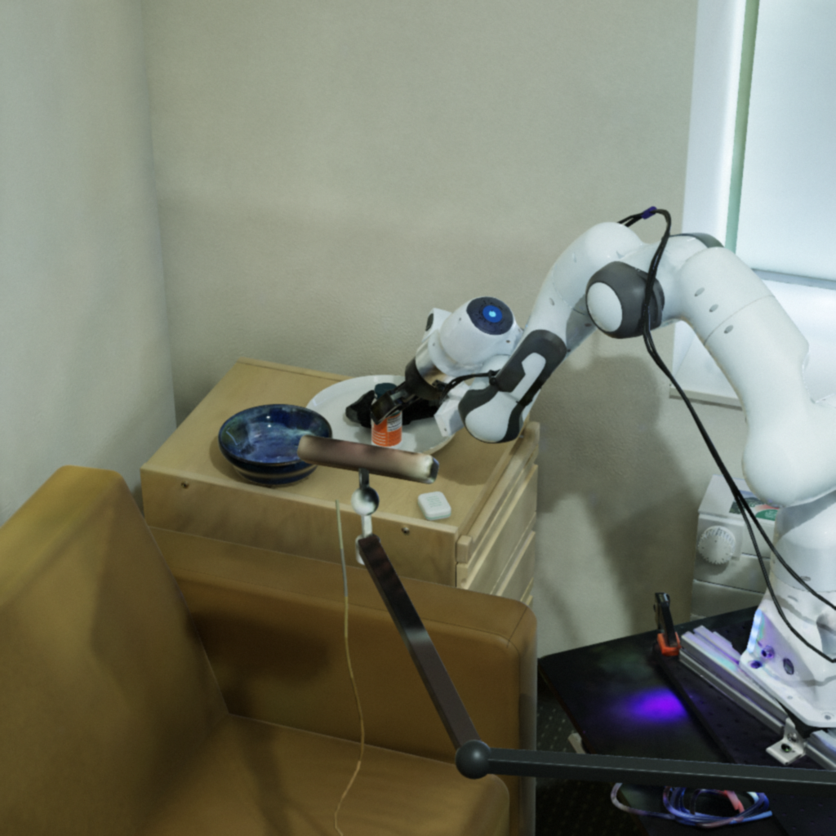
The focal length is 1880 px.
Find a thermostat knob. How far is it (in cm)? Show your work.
Pixel: (717, 550)
Edges: (699, 541), (733, 552)
Apparent size = sqrt((733 - 699)^2 + (552 - 541)^2) = 36 px
Physical size: about 5.9 cm
Distance from the camera = focal length * physical size / apparent size = 1880 * 5.9 / 36 = 308.1 cm
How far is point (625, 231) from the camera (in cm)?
256.3
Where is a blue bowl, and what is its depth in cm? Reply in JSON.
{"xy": [255, 432], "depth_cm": 309.1}
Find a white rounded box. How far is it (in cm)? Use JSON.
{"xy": [437, 500], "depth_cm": 294.2}
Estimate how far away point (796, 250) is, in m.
3.398
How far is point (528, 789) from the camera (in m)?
2.915
